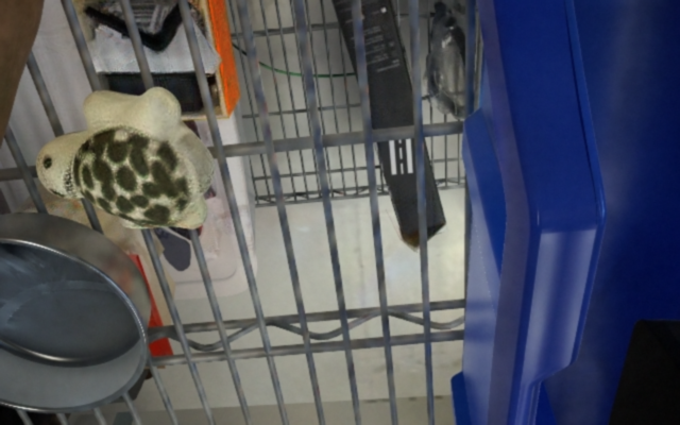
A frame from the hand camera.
**How far forward must the end effector still travel before its fingertips come level with the turtle plush seen at [153, 160] (cm)? Format: JSON**
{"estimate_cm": 11.5}

**How far forward must the end effector still travel before its fingertips come level with the spot at [619, 249] (cm)? Format: JSON**
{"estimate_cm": 14.1}

**How far forward must the end effector still travel before its fingertips come level with the spot at [662, 283] (cm)? Format: JSON**
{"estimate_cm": 14.3}

**How far forward must the end effector still travel before its fingertips come level with the spot at [159, 154] (cm)? Format: JSON**
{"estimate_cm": 11.7}

**In which direction and by how much should the end effector translate sideways to align with the turtle plush seen at [153, 160] (cm)? Format: JSON Count right as positive.**
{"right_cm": -5.7}

**Should the TCP slide left or right to align with the spot at [619, 249]? Format: JSON**
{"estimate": "right"}

**How far is the spot at [159, 154] displaced sideways from the gripper fingers (cm)? Format: JSON Use signs: + is right.**
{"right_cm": -5.5}

**How far apart sideways are the gripper tips and the spot at [662, 283], and in what direction (cm)? Format: JSON Count right as positive.**
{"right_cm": 14.7}

